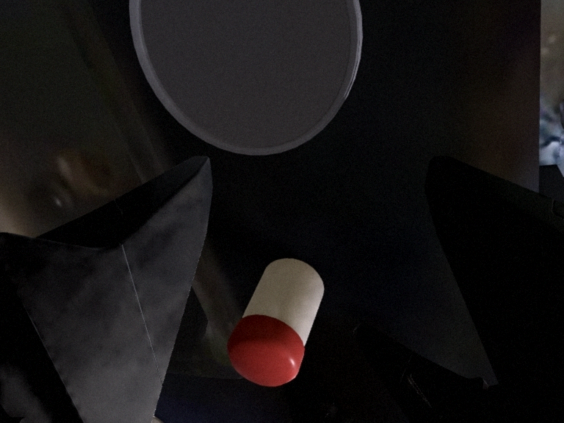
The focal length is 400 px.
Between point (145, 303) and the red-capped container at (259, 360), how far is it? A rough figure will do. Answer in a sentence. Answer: Taking depth into account, the red-capped container at (259, 360) and point (145, 303) are 15 centimeters apart.
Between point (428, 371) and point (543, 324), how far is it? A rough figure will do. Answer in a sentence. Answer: Taking depth into account, point (543, 324) and point (428, 371) are 19 centimeters apart.
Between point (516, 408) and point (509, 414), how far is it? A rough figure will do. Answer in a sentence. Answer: Taking depth into account, point (509, 414) and point (516, 408) are 19 centimeters apart.
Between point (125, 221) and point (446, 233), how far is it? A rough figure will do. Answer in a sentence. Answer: Taking depth into account, point (446, 233) and point (125, 221) are 7 centimeters apart.
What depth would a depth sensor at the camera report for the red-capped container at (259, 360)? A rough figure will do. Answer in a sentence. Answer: Along the camera's viewing axis, the red-capped container at (259, 360) is 21 centimeters out.
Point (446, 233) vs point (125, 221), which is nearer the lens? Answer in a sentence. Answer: Of point (125, 221) and point (446, 233), the one nearer the lens is point (125, 221).
